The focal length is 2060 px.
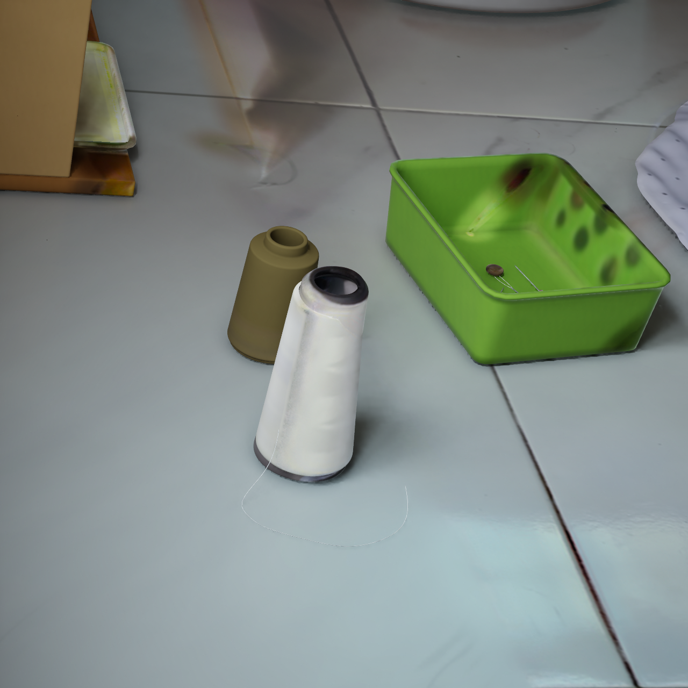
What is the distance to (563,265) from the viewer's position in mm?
1276

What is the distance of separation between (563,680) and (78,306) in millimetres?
357

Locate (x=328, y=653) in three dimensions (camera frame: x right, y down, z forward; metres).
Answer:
(-0.007, 0.143, 0.949)

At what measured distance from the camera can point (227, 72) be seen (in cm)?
141.4

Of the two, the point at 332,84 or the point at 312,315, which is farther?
the point at 332,84

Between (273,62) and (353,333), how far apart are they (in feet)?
1.547

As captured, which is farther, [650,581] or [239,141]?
[239,141]

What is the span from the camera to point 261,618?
96.0cm

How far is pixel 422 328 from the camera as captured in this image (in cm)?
119.2

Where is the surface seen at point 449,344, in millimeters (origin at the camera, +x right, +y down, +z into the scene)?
(61, 0, 1183)

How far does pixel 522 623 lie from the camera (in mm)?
992

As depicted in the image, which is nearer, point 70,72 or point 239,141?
point 70,72

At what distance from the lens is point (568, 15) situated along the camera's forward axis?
5.249ft

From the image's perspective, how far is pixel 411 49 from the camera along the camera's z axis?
1.498m

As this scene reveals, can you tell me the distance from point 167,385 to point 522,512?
0.658ft

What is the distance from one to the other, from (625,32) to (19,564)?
2.658ft

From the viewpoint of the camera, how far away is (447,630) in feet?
3.208
